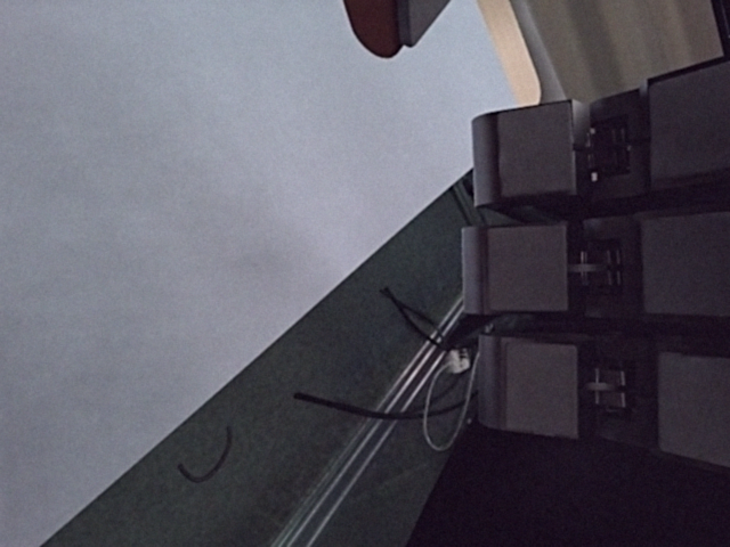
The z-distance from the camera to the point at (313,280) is 22.9 cm.
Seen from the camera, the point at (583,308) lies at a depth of 13.7 cm.
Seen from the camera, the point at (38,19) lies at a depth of 16.5 cm.
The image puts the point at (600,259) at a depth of 13.5 cm.
